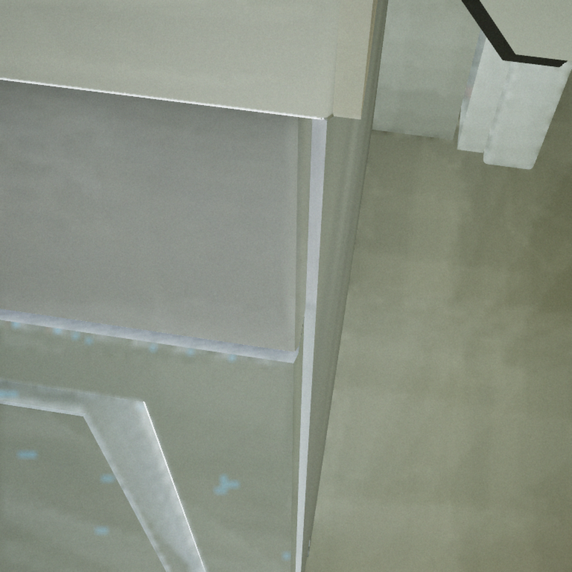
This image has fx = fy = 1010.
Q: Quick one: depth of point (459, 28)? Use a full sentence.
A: From the lens, point (459, 28) is about 1.053 metres away.
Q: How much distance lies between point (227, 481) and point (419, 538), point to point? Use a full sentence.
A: distance from point (227, 481) to point (419, 538) is roughly 0.610 metres
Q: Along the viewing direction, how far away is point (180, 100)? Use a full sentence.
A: Point (180, 100) sits 0.167 metres from the camera.
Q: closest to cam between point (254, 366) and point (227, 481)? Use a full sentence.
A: In the depth comparison of point (254, 366) and point (227, 481), the closer one is point (254, 366).
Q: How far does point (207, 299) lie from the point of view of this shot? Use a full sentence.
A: The distance from the camera to point (207, 299) is 0.282 metres.
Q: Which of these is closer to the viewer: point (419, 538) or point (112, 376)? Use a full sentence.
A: Of the two, point (419, 538) and point (112, 376), the one nearest the camera is point (112, 376).
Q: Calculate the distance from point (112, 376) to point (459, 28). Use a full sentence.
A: The actual distance between point (112, 376) and point (459, 28) is close to 0.803 metres.
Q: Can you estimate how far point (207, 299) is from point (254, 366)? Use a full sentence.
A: The estimated distance from point (207, 299) to point (254, 366) is 0.044 metres.
